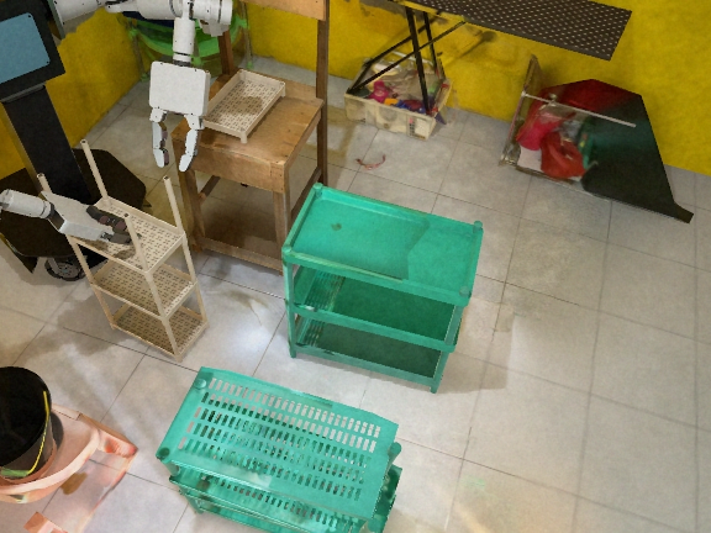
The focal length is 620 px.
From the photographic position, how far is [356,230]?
2021mm

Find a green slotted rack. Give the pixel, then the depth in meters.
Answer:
[359,504], 1.478 meters

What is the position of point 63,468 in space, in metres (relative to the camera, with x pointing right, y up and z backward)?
(-0.840, -0.582, -1.856)

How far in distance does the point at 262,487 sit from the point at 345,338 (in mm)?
974

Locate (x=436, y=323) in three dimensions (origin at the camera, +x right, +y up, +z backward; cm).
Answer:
(28.4, -20.1, -216.3)

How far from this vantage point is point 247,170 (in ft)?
7.278

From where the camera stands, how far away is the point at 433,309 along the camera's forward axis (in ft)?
7.227

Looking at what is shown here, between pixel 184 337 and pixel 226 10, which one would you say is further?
pixel 184 337

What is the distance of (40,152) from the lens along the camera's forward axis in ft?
7.296

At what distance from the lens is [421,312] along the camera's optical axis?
86.30 inches

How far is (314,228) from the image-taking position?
201.5 centimetres

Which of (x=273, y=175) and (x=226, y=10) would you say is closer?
(x=226, y=10)

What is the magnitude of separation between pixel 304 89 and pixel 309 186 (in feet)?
1.301

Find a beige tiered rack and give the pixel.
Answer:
[140, 318]

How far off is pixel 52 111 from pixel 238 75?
2.126 feet

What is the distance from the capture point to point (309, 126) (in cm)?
229.7

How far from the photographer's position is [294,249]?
1956mm

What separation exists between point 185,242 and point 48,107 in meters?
0.661

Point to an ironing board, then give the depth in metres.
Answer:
[523, 19], 2.575 metres

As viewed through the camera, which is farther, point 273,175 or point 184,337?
point 184,337
